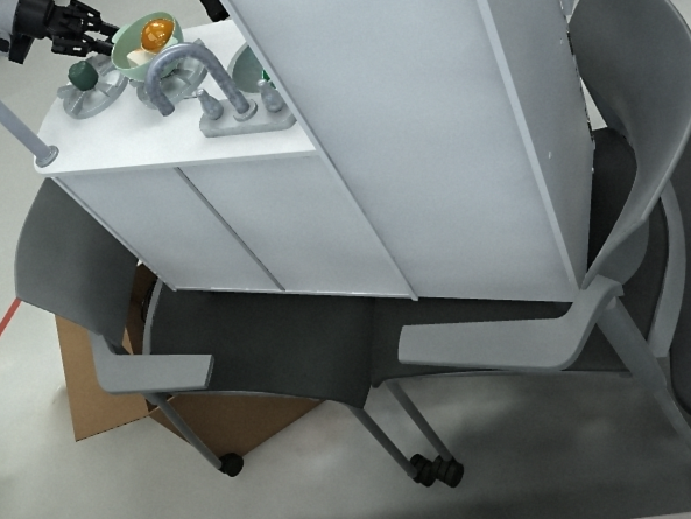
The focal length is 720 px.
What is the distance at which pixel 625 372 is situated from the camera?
1083 mm

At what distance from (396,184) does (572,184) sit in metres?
0.258

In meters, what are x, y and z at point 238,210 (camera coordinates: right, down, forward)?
(-0.163, -0.074, 1.076)

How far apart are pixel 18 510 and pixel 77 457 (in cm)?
20.6

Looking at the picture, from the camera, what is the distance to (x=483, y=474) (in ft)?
4.960

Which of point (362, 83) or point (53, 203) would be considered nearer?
point (362, 83)

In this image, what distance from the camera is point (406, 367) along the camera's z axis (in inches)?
46.18

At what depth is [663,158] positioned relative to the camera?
0.856 meters

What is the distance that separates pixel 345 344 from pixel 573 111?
1.735 ft

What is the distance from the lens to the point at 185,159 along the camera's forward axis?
0.984m

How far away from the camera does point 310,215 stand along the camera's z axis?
1038mm

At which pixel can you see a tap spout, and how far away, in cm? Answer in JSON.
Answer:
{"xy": [234, 99], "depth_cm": 93.2}

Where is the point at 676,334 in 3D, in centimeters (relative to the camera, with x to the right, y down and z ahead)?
(51.7, 11.3, 121.2)

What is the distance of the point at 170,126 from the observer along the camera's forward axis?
1.041m

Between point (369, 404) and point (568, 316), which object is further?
point (369, 404)

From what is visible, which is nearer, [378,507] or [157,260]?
[157,260]

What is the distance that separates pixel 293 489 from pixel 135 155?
0.920 m

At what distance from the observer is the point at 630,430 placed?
1.451m
